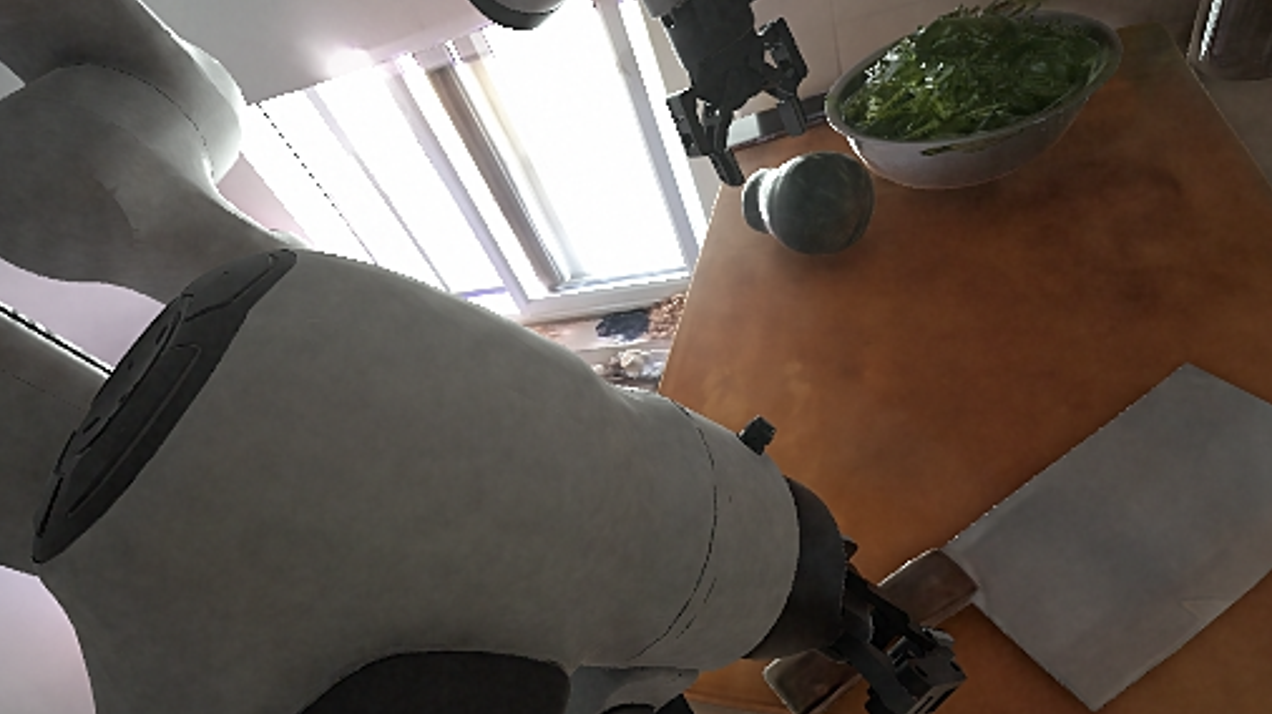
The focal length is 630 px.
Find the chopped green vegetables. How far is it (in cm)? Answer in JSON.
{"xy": [971, 71], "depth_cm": 55.6}
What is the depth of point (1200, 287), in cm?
44.6
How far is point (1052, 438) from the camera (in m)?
0.410
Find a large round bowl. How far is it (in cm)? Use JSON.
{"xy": [886, 162], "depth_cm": 60.0}
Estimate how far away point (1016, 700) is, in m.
0.323
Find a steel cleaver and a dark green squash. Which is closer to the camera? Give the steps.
Steel cleaver: at (1170, 499), depth ≈ 35.3 cm
Dark green squash: at (780, 202), depth ≈ 57.8 cm
Depths: 35.3 < 57.8
Closer to the camera: steel cleaver
